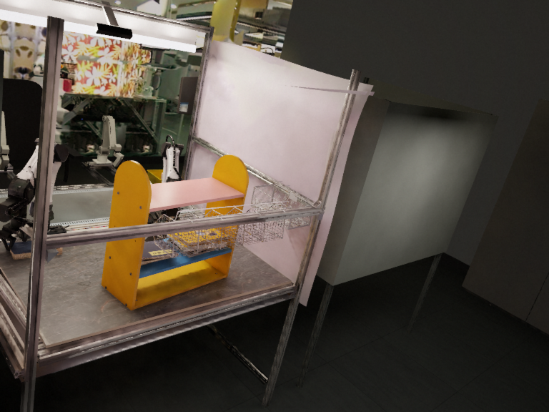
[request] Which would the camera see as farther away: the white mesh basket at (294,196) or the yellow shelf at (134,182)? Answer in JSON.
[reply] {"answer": "white mesh basket"}
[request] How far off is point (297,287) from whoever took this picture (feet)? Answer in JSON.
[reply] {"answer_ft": 7.6}
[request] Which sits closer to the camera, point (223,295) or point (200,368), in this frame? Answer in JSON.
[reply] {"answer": "point (223,295)"}
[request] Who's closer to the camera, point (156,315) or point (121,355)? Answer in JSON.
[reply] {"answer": "point (156,315)"}
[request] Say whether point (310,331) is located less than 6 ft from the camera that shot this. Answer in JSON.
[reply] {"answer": false}
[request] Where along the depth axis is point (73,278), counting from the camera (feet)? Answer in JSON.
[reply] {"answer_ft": 6.2}
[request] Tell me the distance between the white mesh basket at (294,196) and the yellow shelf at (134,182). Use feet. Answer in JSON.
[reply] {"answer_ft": 2.7}
